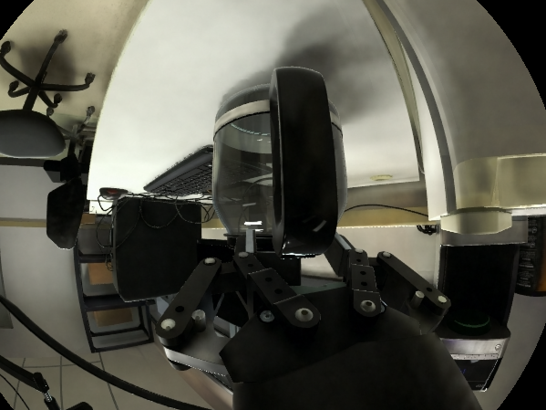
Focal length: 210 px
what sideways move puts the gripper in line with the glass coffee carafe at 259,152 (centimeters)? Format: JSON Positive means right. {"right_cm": -2.4}
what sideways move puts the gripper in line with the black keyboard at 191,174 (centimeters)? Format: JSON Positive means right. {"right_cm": -16.3}
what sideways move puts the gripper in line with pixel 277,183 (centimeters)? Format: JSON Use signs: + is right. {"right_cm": -1.1}
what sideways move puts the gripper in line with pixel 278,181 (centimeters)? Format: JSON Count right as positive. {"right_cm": -1.0}
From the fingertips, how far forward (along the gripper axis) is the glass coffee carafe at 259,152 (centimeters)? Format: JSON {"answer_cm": 2.2}
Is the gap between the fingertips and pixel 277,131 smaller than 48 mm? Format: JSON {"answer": false}
